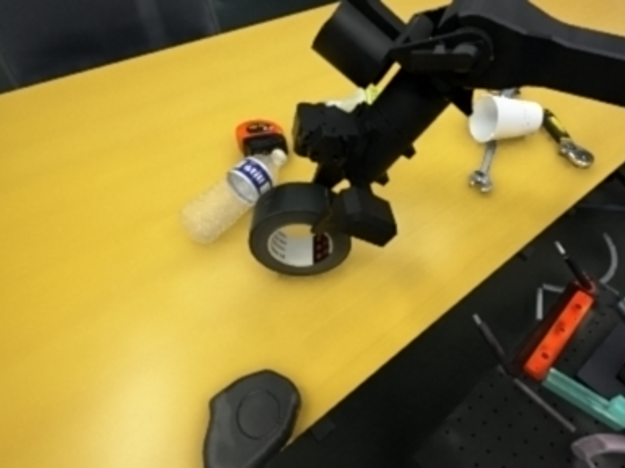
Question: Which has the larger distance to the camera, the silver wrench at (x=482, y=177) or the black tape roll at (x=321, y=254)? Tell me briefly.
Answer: I think the silver wrench.

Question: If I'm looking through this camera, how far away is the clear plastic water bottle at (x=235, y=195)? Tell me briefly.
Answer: I'd say 54.5cm.

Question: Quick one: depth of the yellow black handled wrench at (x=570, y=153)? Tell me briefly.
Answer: Somewhere near 65.1cm.

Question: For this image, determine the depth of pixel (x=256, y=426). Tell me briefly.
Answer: That's 37.4cm.

